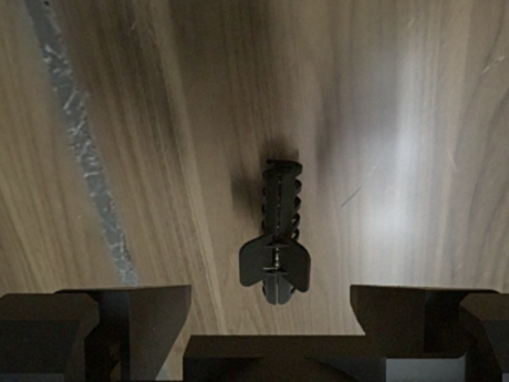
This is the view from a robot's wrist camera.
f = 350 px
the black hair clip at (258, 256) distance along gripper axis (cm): 3
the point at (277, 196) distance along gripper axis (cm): 3
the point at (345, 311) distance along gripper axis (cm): 10
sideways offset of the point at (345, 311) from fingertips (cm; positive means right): 6
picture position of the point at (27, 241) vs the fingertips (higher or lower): higher
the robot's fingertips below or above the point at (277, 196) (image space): below
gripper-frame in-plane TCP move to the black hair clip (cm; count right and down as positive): (-1, -1)
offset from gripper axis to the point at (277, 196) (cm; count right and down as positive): (1, -5)
